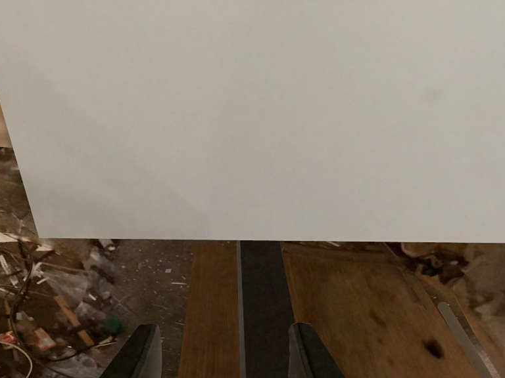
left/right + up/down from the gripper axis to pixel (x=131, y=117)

0.023 m to the left and 0.051 m up

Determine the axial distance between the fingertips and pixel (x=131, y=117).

0.024 m

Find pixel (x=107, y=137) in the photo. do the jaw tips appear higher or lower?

lower

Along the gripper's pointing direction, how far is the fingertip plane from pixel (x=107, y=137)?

0.024 m

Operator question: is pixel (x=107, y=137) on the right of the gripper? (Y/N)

N

